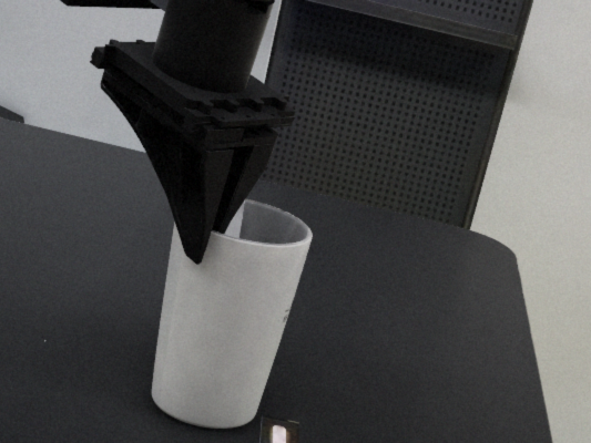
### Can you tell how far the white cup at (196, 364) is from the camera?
approx. 2.4 ft

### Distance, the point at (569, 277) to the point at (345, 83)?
approx. 1.3 ft

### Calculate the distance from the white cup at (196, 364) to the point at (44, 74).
approx. 3.4 ft

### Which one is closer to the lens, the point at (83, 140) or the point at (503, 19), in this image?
the point at (83, 140)

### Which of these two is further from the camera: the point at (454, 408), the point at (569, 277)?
the point at (569, 277)

